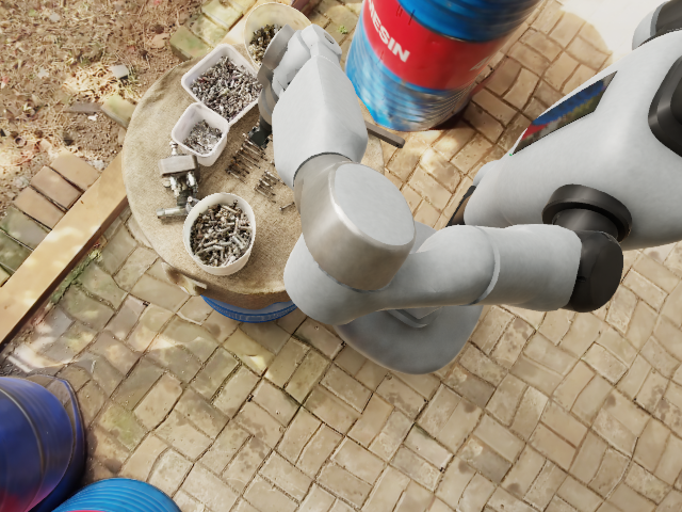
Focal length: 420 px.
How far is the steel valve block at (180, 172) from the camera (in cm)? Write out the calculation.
Actual span ≈ 8.2 cm
Edges: (160, 177), (199, 168)
Span in pixels = √((199 − 160)² + (177 − 168)²) = 40 px
Depth = focal length × actual span ÷ span in pixels = 420 × 8.2 ÷ 40 = 86.1 cm
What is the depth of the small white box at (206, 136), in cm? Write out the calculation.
Actual span ≈ 10.7 cm
Edges: (179, 119), (223, 148)
Span in pixels = √((223 − 179)² + (148 − 119)²) = 53 px
Depth = focal length × actual span ÷ span in pixels = 420 × 10.7 ÷ 53 = 84.8 cm
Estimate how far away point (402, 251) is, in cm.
32.6
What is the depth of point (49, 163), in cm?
178.6
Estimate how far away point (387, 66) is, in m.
1.629
